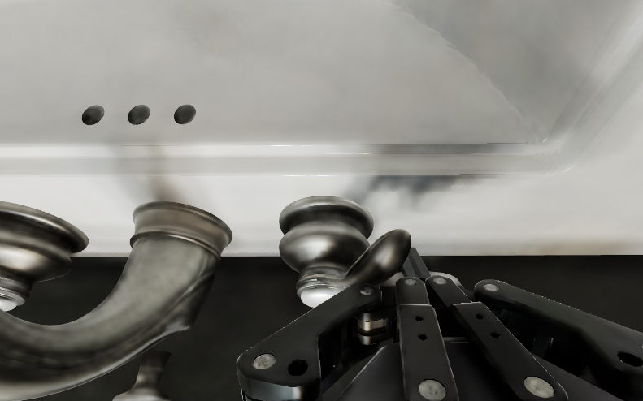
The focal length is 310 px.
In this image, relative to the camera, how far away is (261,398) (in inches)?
3.06

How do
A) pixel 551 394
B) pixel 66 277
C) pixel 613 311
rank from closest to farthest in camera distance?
pixel 551 394 → pixel 613 311 → pixel 66 277

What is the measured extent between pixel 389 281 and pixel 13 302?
236 millimetres

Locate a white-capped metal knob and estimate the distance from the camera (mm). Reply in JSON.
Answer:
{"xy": [146, 381], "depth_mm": 171}

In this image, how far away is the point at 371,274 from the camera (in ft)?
0.403

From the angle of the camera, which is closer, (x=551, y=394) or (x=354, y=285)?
(x=551, y=394)

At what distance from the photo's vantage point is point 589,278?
0.729 feet

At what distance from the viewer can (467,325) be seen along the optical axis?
8.4cm

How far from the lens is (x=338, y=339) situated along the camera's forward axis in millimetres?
100

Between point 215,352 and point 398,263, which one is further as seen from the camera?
point 215,352

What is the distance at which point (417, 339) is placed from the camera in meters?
0.079

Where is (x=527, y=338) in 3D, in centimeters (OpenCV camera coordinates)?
(8.0, 5.4, 10.2)

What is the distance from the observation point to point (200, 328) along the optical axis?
0.231 m

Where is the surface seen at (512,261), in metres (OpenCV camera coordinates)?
(0.164, 0.056, 0.238)

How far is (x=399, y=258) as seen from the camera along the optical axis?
4.63 inches

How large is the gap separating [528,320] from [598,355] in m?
0.028

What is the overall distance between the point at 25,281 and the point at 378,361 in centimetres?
24.4
